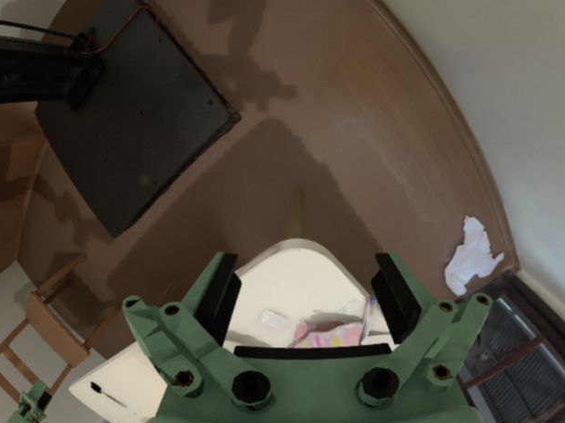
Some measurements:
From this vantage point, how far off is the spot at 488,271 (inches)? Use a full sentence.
The distance between the lens and the spot at 488,271 is 40.2 inches.
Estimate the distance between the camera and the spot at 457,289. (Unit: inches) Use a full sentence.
From the look of it, the spot at 457,289 is 42.7 inches from the camera.
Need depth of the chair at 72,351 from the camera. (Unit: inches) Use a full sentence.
The camera sees the chair at 72,351 at a depth of 33.8 inches.
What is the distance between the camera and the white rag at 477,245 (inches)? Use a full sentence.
Along the camera's viewing axis, the white rag at 477,245 is 38.4 inches out.
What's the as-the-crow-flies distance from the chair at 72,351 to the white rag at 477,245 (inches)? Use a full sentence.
The actual distance between the chair at 72,351 and the white rag at 477,245 is close to 83.1 inches.
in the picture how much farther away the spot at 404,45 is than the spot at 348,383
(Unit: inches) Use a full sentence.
The range offset of the spot at 404,45 beyond the spot at 348,383 is 27.1 inches.
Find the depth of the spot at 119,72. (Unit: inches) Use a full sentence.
The camera is separated from the spot at 119,72 by 20.2 inches.
